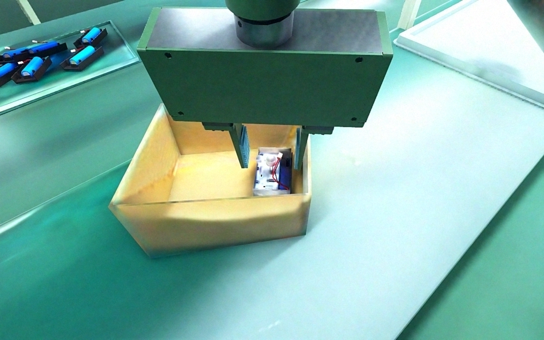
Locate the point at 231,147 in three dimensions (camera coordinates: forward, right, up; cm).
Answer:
(43.1, -5.9, 3.3)

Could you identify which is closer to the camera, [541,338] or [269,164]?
[269,164]

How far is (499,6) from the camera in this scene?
72.2cm

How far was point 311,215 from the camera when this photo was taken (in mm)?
366

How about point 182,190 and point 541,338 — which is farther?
point 541,338

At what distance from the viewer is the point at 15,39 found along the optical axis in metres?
0.80

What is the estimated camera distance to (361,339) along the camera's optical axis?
278 millimetres

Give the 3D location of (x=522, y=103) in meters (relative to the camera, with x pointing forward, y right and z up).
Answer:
(0.500, 0.424, 0.112)

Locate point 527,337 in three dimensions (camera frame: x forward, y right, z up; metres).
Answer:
(0.853, 0.736, -0.484)

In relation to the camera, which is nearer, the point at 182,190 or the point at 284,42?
the point at 284,42

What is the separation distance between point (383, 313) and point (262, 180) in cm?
19.2

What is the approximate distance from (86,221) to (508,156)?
1.894ft

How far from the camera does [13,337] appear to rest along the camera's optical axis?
11.19 inches

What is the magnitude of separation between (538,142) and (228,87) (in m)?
0.49

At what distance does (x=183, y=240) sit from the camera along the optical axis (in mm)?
326

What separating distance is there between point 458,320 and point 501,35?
2.565 ft

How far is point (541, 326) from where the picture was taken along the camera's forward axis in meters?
0.87

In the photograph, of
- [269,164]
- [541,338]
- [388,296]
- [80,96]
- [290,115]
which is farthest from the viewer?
[541,338]

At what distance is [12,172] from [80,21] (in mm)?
628

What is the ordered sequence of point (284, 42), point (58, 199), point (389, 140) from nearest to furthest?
point (284, 42)
point (58, 199)
point (389, 140)

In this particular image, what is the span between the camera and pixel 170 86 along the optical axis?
206 millimetres

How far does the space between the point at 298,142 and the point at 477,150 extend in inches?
12.26

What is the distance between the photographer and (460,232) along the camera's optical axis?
0.35 metres
